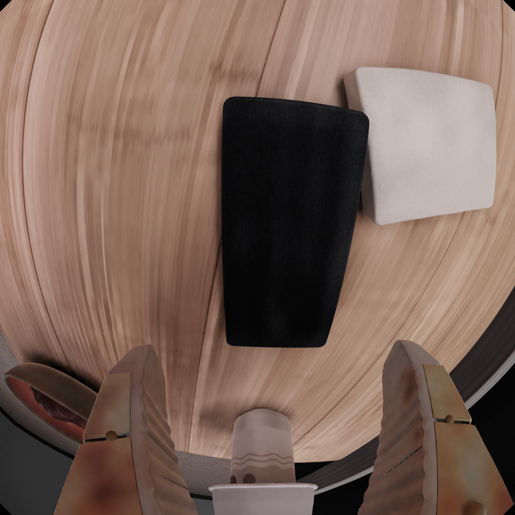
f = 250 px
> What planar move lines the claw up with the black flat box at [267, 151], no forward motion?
The move is 0.00 m to the left and 0.07 m up.
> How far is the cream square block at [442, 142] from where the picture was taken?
Roughly 0.09 m.
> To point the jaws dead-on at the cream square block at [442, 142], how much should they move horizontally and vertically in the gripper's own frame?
To line the gripper up with the cream square block at [442, 142] in its own frame, it should move 0.09 m to the right and 0.08 m up.
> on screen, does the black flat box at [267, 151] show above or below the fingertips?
In the image, the black flat box at [267, 151] is above the fingertips.
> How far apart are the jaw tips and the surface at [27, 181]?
Roughly 0.20 m.
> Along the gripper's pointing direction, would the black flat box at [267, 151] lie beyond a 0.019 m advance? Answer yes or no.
yes
